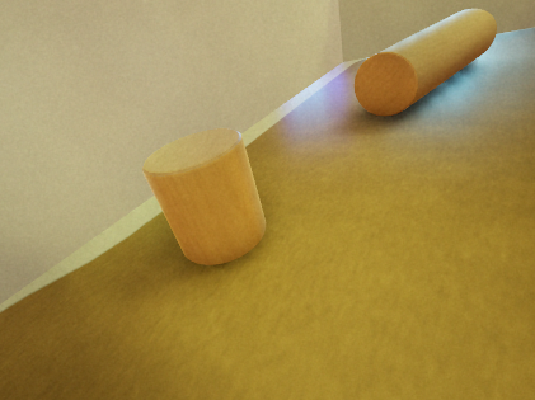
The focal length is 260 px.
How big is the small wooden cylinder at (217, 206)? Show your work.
Actual size ~ 3.9 cm
Edges: (183, 137), (242, 255)
Apparent size = sqrt((242 - 183)**2 + (255 - 137)**2) = 132 px
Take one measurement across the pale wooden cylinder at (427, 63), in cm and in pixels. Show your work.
Actual size ~ 2.7 cm
Edges: (413, 34), (438, 84)
Apparent size = sqrt((438 - 413)**2 + (84 - 34)**2) = 56 px
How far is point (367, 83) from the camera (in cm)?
12.7
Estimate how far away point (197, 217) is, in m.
0.067
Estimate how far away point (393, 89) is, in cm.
11.9
